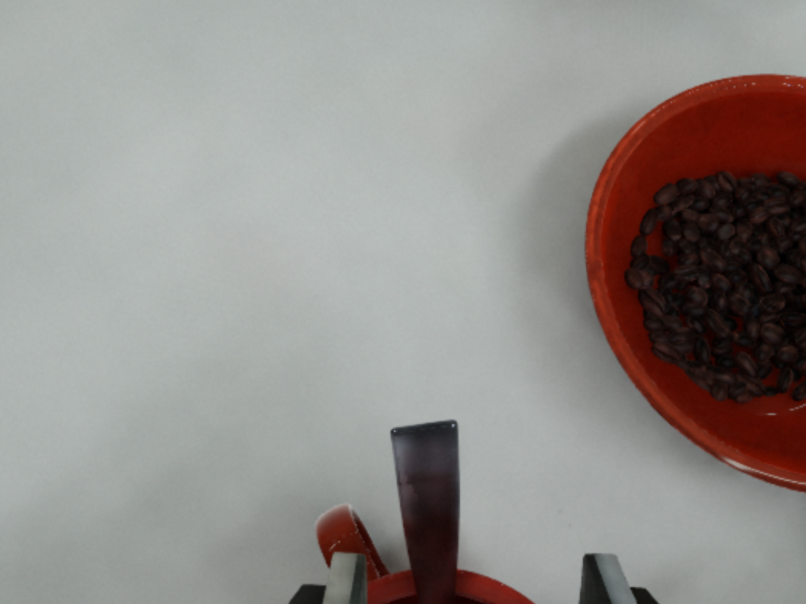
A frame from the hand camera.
Question: Is the closest approach of the TCP's axis to the point at (x=502, y=458) within 30mm?
Answer: no

Question: What is the two-direction offset between the gripper axis and the metal utensil at pixel (x=419, y=457)? Reply in plain English.
Answer: About 12mm left and 18mm up.

Question: how much do we translate the arm in the plane perpendicular to the gripper's axis to target the point at (x=696, y=286)
Reply in plain English.
Answer: Approximately 106mm right and 9mm up.

Question: Where is the point at (x=543, y=234) vertically relative to where my hand is pointing, in the wrist camera image? Reply in plain English.
Answer: Shift 28mm up to line up.

